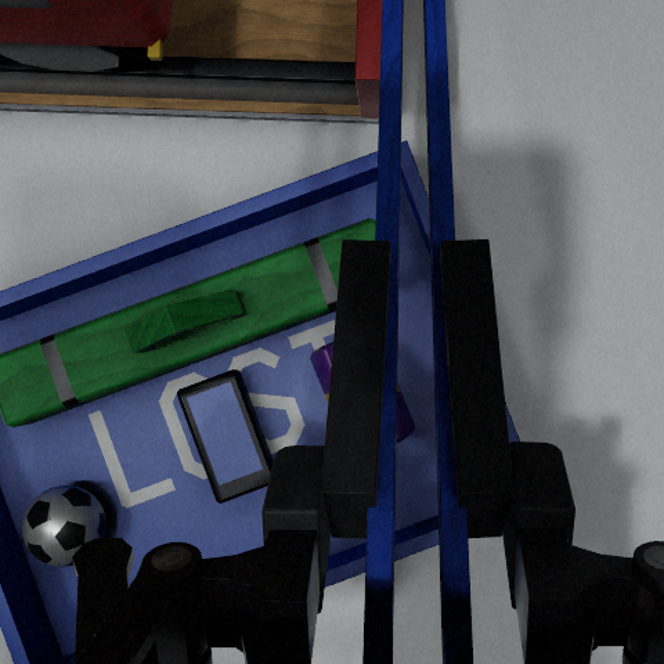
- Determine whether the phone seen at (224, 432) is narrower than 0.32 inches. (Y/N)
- N.
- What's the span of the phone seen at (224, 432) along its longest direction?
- 1.3 inches.
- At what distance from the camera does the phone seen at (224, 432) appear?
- 11.3 inches.
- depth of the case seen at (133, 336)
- 10.5 inches.
